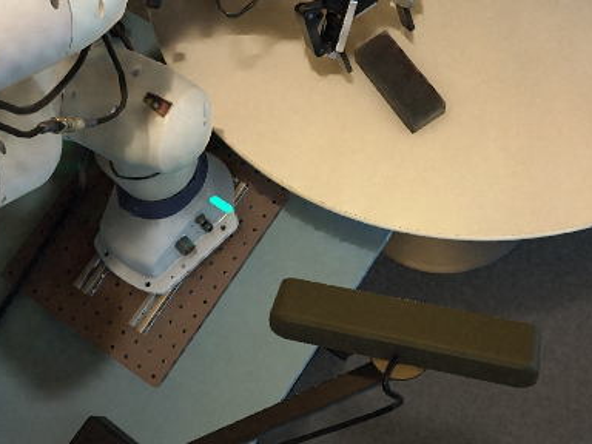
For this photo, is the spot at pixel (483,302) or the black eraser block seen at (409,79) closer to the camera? The black eraser block seen at (409,79)
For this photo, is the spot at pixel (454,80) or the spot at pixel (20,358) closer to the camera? The spot at pixel (454,80)
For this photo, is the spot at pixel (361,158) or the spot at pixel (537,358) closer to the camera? The spot at pixel (537,358)
